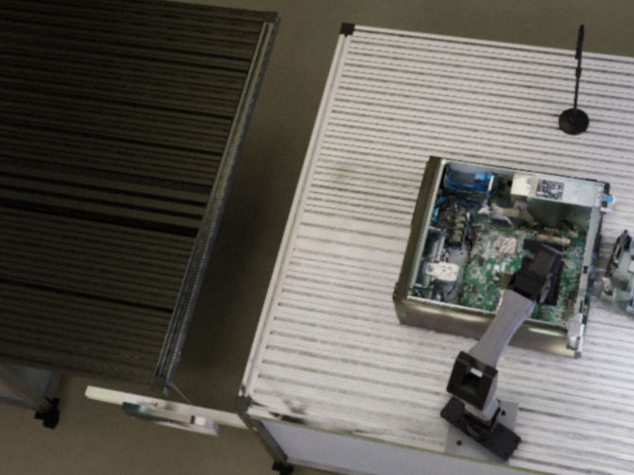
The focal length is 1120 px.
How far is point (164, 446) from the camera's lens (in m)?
3.589

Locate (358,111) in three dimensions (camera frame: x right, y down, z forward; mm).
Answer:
(120, -361, 3198)

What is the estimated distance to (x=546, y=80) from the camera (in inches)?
123.84

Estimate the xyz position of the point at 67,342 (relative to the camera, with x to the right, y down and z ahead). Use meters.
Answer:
(-0.666, 0.281, 3.036)

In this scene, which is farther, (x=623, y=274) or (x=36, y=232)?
(x=36, y=232)

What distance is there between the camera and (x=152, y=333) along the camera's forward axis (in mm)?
3009

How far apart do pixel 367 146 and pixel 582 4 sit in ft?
4.428

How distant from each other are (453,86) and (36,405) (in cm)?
161.6

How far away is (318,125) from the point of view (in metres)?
3.198

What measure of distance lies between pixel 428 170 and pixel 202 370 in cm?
118.9

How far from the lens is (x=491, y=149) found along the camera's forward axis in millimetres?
3081

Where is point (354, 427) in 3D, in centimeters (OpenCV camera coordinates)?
(9.4, 47.6, 283.1)

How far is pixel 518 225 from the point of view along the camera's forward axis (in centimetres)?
295.2

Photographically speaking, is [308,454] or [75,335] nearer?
[75,335]

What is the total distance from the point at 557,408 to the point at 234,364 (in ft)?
4.112

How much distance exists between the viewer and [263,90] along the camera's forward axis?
13.421 feet

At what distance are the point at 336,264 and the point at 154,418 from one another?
0.639 meters

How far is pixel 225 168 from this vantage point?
319.8 centimetres

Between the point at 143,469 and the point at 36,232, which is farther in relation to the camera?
the point at 143,469

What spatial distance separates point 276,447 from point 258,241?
2.825 ft

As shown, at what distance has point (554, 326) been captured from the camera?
266.8cm

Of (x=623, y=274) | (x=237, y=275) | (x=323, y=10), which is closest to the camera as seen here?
(x=623, y=274)

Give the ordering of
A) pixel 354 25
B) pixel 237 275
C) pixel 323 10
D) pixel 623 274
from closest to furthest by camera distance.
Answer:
pixel 623 274
pixel 354 25
pixel 237 275
pixel 323 10
